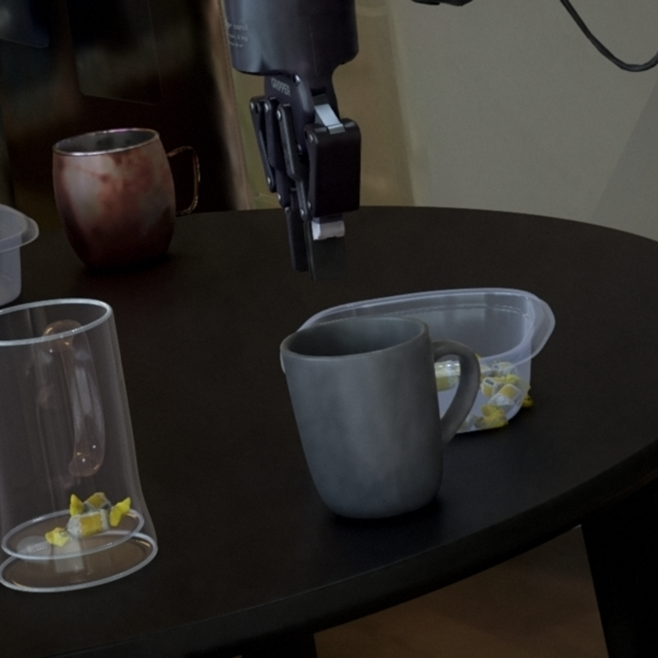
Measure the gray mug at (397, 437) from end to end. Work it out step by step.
True span ~ 12.6 cm
Endpoints: (370, 315), (413, 510)
Apparent span = sqrt((413 - 370)**2 + (510 - 315)**2) = 200 px
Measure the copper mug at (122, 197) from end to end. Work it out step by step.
True span ~ 12.2 cm
Endpoints: (56, 204), (199, 190)
Apparent span = sqrt((199 - 56)**2 + (204 - 190)**2) = 144 px
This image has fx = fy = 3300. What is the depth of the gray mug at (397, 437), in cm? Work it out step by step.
Distance = focal length * true span / apparent span = 3300 * 12.6 / 200 = 207.9 cm
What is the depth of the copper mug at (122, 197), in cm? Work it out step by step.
Distance = focal length * true span / apparent span = 3300 * 12.2 / 144 = 279.6 cm
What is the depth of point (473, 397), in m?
1.995
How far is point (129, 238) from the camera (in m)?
2.632
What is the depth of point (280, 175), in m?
1.933
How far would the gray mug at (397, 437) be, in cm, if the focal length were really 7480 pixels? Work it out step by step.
Distance = focal length * true span / apparent span = 7480 * 12.6 / 200 = 471.2 cm
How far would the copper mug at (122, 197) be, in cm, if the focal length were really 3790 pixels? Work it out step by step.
Distance = focal length * true span / apparent span = 3790 * 12.2 / 144 = 321.1 cm
